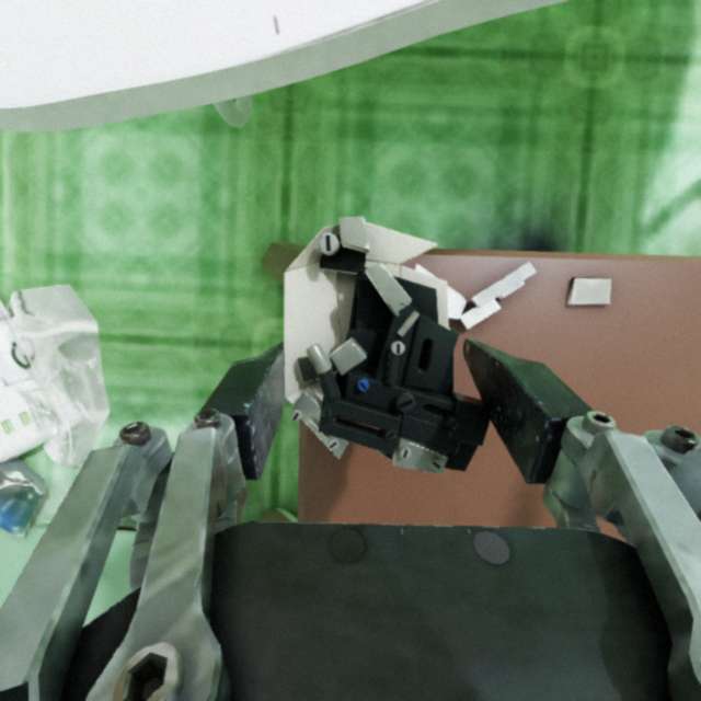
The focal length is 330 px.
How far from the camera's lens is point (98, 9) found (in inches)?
3.66

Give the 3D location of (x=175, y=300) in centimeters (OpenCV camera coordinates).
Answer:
(-19.2, -5.5, 36.3)

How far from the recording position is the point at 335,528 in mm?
48

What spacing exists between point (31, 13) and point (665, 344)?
30.8 centimetres

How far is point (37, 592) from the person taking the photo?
0.035m

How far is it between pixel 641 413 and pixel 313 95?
40.2cm

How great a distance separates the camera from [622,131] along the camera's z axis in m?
0.344

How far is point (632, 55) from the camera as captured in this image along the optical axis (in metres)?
0.340

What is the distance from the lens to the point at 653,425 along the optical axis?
19.8 cm

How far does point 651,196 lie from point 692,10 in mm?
188

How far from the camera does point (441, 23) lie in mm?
99

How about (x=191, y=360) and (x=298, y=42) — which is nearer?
(x=298, y=42)

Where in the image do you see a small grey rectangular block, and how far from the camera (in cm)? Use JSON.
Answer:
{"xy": [578, 291], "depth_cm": 19.0}

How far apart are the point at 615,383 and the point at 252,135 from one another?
39.3 cm

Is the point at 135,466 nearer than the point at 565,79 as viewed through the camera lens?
Yes

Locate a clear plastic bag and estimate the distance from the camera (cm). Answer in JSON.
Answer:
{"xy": [68, 337], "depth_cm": 33.6}

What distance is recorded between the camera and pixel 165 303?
14.30 inches

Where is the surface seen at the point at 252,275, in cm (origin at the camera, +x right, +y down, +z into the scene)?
(-10.7, -8.2, 36.0)

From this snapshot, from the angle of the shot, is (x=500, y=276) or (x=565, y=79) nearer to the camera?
(x=500, y=276)
